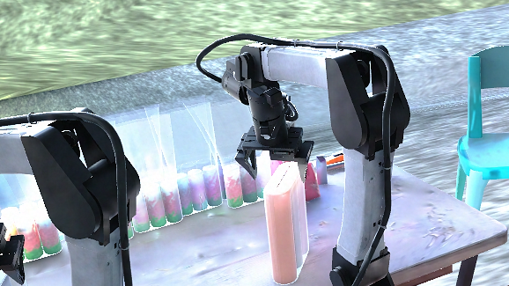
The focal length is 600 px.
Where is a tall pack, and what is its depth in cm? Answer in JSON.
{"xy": [289, 260], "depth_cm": 113.7}
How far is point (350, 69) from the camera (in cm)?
78.8
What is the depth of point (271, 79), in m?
0.952
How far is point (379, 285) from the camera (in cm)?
97.0
